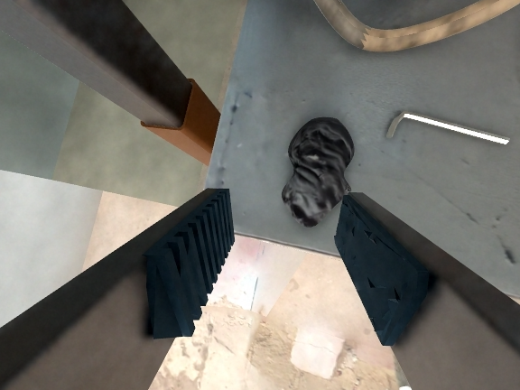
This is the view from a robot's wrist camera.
Q1. Estimate depth: the black rag near (325, 143).
A. 19.9 centimeters
B. 10.2 centimeters
A1. A

Q2. Gripper vs the black rag near (325, 143) in the camera picture: move up or move down to point straight at it?
A. down
B. up
A2. B

Q3. Would the gripper still be short of pixel (335, 145) after advancing 20 centimeters in the direction it points?
A. Yes
B. No
A3. B

Q4. Is my end effector aligned on pixel (335, 145) inside 3 centimeters?
A. Yes
B. No
A4. B

Q5. Tell me whether the black rag near (325, 143) sits left of the fingers.
A. Yes
B. No
A5. B

Q6. Shift needed to aim at pixel (58, 29), excluding any forward motion?
A. 29.9 centimeters right / 15.5 centimeters up
B. 29.9 centimeters left / 15.5 centimeters down
C. 29.9 centimeters right / 15.5 centimeters down
D. 29.9 centimeters left / 15.5 centimeters up
A6. D

Q7. Is pixel (477, 131) on the left or right of the gripper as seen in the photo?
A. right
B. left
A7. A

